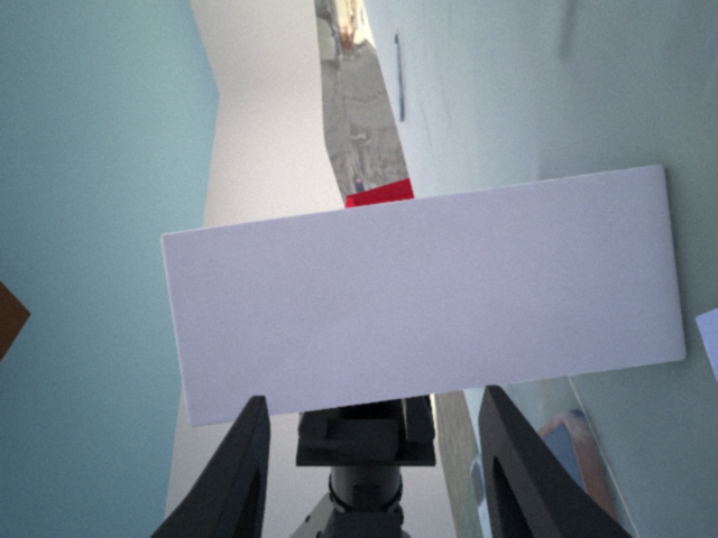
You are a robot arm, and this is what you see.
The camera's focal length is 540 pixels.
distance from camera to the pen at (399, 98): 88.7 cm
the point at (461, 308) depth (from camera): 18.3 cm
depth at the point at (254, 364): 18.4 cm
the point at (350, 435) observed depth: 38.7 cm
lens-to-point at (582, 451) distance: 27.5 cm
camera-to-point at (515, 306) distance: 18.3 cm
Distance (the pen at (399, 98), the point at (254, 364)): 77.6 cm
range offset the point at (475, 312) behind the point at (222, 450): 7.8 cm
